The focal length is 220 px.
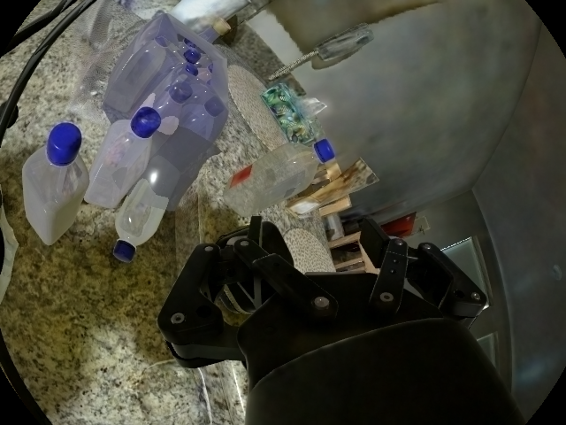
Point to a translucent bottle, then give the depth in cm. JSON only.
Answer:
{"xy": [60, 201], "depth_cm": 12.1}

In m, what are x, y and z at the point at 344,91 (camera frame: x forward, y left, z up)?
(0.956, -0.303, 0.596)

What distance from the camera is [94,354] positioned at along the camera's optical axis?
0.17m

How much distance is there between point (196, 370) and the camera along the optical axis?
0.27 meters

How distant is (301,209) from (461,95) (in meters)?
1.42

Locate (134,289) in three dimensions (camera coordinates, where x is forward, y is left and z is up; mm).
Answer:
(265, 220, -113)

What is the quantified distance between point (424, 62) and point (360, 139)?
66.2cm

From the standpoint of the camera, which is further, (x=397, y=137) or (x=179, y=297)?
(x=397, y=137)

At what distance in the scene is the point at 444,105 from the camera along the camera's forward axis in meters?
1.08

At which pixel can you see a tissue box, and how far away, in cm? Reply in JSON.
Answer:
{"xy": [279, 100], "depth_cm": 67.5}

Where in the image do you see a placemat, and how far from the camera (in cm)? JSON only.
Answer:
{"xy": [247, 99], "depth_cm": 56.9}

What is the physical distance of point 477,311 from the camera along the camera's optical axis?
0.07 metres

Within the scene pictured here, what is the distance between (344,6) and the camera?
0.54 metres

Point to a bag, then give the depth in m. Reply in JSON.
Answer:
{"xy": [356, 180], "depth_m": 0.529}

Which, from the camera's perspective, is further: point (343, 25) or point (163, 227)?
point (343, 25)

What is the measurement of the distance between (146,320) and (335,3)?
3.370 feet

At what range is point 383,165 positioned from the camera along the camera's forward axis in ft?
5.58

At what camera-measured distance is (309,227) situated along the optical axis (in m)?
0.61

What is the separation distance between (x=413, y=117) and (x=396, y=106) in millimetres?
205

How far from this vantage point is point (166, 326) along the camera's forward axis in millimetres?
60

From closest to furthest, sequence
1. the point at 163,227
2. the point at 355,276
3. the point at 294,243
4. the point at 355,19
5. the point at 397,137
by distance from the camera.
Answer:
the point at 355,276
the point at 163,227
the point at 294,243
the point at 355,19
the point at 397,137
